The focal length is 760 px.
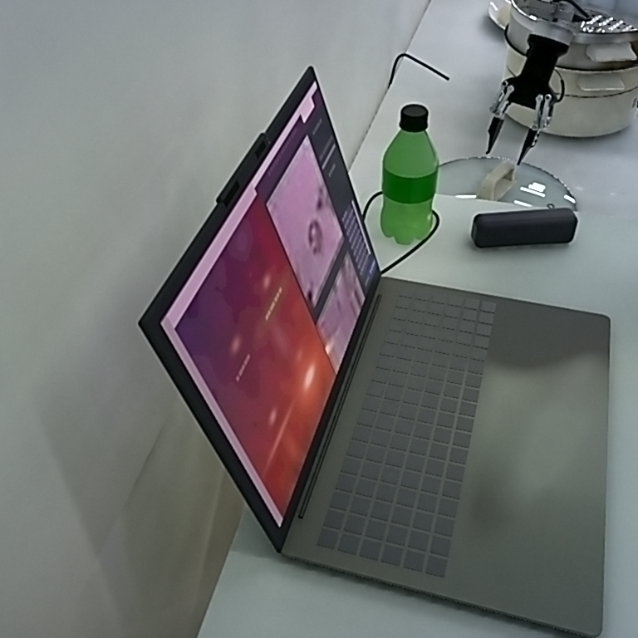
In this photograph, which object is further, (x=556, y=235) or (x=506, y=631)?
(x=556, y=235)

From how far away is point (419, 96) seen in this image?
1640 millimetres

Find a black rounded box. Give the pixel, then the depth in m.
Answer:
(483, 229), 0.892 m

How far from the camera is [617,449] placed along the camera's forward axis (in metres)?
0.70

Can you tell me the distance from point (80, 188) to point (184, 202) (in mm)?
192

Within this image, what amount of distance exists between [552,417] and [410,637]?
25.1cm

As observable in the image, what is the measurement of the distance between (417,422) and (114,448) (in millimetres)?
283

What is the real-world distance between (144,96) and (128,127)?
0.115ft

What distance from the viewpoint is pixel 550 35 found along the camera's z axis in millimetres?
1208

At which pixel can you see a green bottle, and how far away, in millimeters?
(420, 155), 843 millimeters

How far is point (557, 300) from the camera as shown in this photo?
2.787ft

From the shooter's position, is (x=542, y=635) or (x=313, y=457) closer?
(x=542, y=635)

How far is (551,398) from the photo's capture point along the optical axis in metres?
0.73

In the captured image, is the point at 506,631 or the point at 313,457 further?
the point at 313,457

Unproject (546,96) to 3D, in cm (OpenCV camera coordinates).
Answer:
(37.0, -36.2, 123.1)

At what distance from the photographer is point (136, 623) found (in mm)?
829

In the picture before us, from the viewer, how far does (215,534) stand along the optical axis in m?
1.05

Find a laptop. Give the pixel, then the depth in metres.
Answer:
(441, 488), 0.655 metres

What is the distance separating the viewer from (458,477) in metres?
0.66

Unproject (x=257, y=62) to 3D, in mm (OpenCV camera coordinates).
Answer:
(-71, -298, 878)
